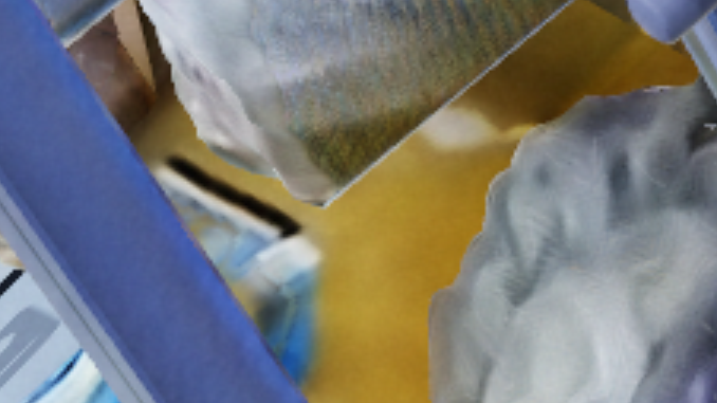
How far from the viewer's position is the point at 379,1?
3.542 feet

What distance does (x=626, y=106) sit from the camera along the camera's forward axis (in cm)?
139.7

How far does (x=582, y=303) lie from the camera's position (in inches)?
53.46

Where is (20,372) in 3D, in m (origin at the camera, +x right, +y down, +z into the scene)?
(-0.119, 0.061, 1.609)

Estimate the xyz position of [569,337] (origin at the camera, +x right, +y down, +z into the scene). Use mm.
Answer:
(63, 41, 1360)

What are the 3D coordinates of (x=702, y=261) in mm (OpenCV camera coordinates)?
(101, 18, 1339)

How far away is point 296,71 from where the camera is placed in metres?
1.075

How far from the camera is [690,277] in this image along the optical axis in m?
1.338

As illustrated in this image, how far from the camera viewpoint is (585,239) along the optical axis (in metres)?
1.381

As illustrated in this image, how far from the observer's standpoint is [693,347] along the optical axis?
1.310 meters

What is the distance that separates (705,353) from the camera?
130.8 centimetres

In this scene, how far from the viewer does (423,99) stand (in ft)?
3.616
